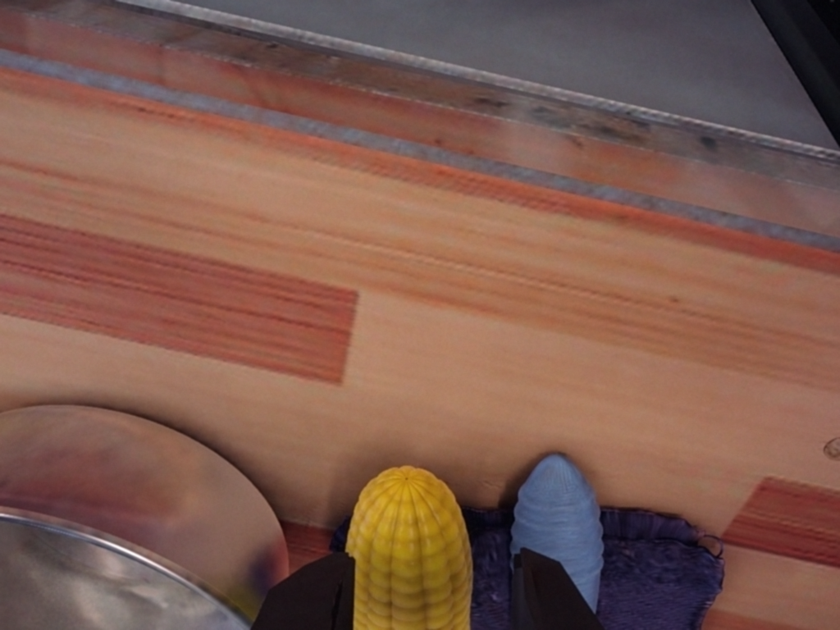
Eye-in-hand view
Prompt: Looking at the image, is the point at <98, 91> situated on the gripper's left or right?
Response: Aligning the TCP with the point at <98, 91> requires a shift to the left.

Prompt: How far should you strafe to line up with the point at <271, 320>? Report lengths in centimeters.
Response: The lateral shift required before the jaws line up with the point at <271, 320> is 3.4 centimeters left.

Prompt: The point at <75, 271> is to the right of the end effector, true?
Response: no

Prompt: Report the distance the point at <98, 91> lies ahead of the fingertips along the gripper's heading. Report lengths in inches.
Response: The approach depth from the fingertips to the point at <98, 91> is about 0.3 inches.

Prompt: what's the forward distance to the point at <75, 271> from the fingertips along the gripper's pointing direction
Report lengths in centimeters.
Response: Measured along the approach axis, the fingertips are short of the point at <75, 271> by 2.7 centimeters.

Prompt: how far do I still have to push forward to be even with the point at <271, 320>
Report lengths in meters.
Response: Projected onto the approach axis, the distance from the fingertips to the point at <271, 320> comes to 0.027 meters.

